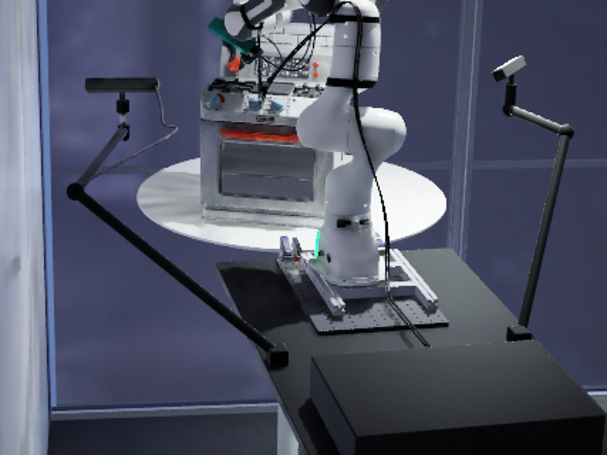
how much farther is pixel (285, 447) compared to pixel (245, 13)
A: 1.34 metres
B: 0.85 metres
B: 0.85 metres
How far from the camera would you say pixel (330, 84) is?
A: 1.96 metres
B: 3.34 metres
B: 3.34 metres
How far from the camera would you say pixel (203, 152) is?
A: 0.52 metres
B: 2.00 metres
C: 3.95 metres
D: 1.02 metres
C: 3.95 metres
